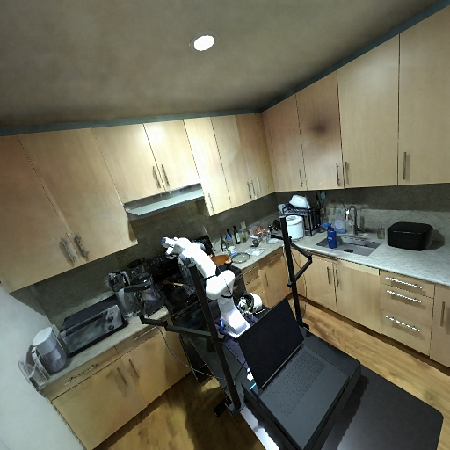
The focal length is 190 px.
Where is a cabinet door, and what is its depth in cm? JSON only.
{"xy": [169, 134], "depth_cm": 175.2}
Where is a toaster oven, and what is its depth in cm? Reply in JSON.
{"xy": [102, 320], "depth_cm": 148.5}
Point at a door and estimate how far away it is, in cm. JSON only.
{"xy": [106, 393], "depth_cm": 145.2}
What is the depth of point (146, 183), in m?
1.69
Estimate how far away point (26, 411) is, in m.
1.07
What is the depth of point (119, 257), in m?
1.91
